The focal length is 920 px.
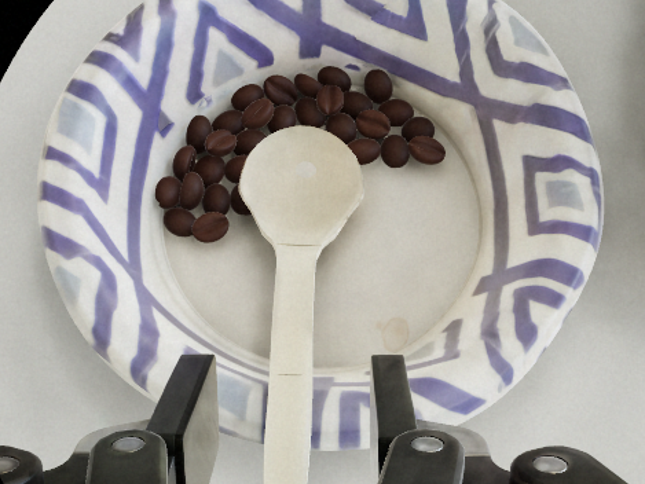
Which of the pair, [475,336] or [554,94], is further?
[554,94]

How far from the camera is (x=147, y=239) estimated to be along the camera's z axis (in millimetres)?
270

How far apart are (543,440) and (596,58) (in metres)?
0.131

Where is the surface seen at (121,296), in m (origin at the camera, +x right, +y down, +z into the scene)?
(-0.051, 0.014, 0.236)

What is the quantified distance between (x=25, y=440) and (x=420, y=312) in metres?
0.116

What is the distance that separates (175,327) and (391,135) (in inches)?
3.64

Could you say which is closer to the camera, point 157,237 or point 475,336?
point 475,336

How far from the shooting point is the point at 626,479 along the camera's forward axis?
250mm

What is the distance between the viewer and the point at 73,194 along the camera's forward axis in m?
0.246

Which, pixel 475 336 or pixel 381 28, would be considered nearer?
pixel 475 336

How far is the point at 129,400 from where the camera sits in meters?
0.261

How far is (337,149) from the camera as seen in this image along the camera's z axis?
11.34 inches

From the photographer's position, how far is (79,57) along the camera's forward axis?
309mm

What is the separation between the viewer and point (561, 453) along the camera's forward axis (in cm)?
14.2

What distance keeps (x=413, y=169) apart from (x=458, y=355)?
77mm

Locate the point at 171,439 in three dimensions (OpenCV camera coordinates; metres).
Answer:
(-0.025, 0.033, 0.153)

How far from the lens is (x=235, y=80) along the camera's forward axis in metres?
0.292
